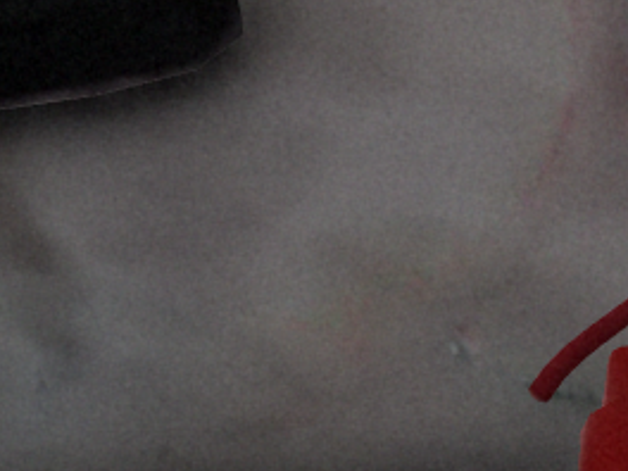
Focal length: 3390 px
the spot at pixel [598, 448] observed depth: 43 centimeters.
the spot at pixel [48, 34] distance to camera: 50 centimeters.
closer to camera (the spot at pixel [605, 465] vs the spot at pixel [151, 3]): The spot at pixel [605, 465].
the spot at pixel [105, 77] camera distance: 50 centimeters.
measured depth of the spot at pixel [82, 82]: 50 centimeters.
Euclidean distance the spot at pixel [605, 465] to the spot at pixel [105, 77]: 11 centimeters.
